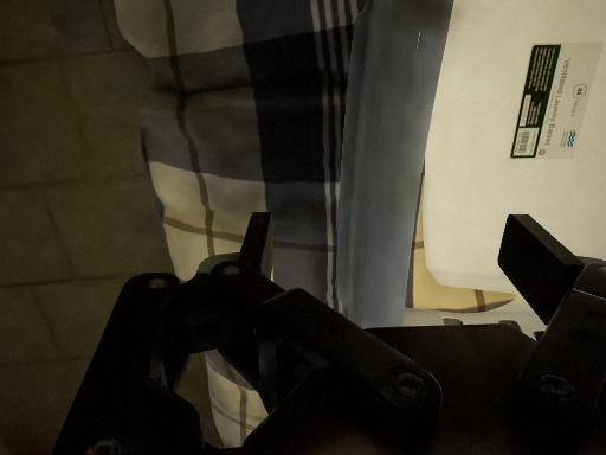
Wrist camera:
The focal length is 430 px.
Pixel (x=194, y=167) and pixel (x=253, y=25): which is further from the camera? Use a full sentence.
Looking at pixel (x=194, y=167) and pixel (x=253, y=25), the one further back is pixel (x=194, y=167).
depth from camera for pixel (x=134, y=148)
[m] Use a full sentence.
In camera coordinates, pixel (x=134, y=148) has a depth of 1.12 m.
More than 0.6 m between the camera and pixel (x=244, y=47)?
no
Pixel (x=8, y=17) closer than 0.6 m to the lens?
no
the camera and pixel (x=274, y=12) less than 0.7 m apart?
yes
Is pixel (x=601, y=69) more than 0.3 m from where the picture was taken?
yes
